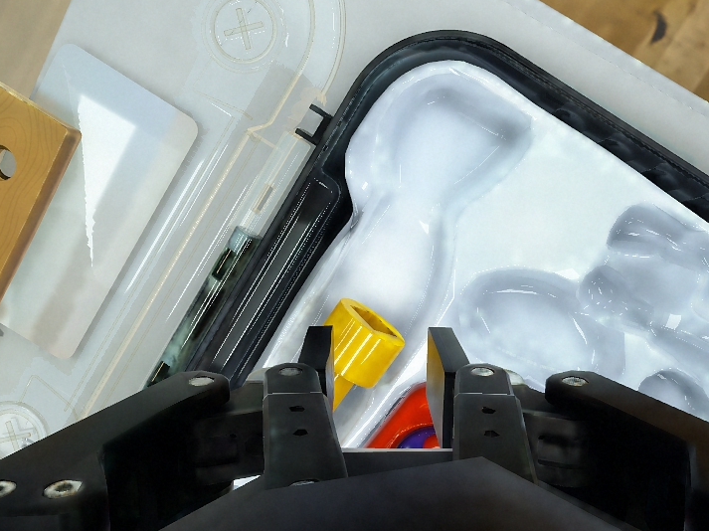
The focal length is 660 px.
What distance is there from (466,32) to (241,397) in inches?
5.82

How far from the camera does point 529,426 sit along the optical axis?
137 millimetres

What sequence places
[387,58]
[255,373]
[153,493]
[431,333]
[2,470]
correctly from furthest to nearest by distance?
1. [387,58]
2. [431,333]
3. [255,373]
4. [153,493]
5. [2,470]

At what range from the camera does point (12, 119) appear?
0.868 feet

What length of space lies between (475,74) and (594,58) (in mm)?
71

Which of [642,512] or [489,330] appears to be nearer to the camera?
[642,512]

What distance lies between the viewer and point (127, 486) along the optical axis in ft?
0.398

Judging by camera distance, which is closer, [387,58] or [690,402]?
[387,58]

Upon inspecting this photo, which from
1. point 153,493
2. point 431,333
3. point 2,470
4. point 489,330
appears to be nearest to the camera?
point 2,470

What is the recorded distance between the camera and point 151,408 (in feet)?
0.412

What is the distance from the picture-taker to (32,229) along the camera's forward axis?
27.9 centimetres

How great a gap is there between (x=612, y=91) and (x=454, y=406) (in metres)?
0.198

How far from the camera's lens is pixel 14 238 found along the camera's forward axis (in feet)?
0.895

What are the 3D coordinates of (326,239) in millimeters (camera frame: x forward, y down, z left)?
(278, -11, 12)

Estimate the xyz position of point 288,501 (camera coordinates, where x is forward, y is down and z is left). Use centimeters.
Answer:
(5.7, 2.0, 0.6)

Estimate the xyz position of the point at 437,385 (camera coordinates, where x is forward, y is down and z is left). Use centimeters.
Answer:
(16.5, 3.0, -2.1)

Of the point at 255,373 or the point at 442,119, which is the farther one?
the point at 442,119

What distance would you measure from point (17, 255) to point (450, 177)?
0.183 meters

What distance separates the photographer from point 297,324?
248 millimetres

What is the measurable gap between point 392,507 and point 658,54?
1.271ft

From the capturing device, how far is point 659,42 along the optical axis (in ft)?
1.218

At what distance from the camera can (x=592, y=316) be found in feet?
0.823

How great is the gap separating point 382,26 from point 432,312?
0.385 feet
